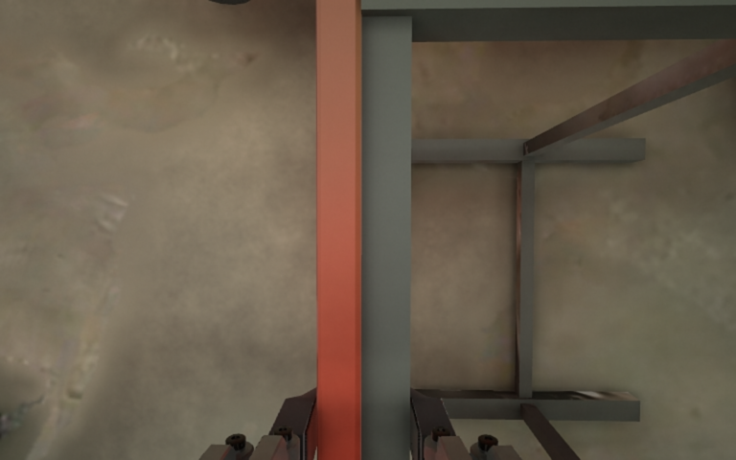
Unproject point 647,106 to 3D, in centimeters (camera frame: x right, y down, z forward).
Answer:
(19.3, -8.5, 27.5)

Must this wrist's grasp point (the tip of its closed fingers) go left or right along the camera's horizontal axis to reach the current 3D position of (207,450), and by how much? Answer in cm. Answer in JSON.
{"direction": "left", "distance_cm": 3.9}

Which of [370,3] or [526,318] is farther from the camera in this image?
[526,318]

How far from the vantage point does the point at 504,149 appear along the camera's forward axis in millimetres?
490

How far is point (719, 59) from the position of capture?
0.683 feet

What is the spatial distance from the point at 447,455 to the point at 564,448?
1.259ft

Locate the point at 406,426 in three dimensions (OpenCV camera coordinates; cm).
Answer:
(1.4, 7.3, 14.7)

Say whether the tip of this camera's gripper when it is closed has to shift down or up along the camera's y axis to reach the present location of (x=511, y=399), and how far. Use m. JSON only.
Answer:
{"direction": "down", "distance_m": 0.138}

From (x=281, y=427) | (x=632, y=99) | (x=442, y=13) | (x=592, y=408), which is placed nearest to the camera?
(x=281, y=427)

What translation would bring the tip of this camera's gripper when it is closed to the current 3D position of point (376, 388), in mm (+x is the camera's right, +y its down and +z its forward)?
(5, -14, -37)

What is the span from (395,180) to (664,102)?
231 millimetres

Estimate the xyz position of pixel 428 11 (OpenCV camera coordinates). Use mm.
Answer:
(21, -77, 140)

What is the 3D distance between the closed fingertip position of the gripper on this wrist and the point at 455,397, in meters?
0.365

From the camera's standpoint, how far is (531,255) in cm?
49.7

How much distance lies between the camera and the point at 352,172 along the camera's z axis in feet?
0.459

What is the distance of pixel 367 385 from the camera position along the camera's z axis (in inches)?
5.79

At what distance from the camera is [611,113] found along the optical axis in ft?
0.997

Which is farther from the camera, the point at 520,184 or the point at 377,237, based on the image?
the point at 520,184

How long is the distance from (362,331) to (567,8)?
134 millimetres

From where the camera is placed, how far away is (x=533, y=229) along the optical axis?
0.496m

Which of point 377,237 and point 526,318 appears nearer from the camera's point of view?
point 377,237

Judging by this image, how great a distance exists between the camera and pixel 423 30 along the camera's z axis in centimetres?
15.3

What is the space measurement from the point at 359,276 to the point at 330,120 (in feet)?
0.184

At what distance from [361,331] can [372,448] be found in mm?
44

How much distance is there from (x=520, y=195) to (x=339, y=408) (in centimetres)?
42.2

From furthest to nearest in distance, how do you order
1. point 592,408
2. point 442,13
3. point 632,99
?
point 592,408
point 632,99
point 442,13

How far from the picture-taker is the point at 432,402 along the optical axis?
147mm
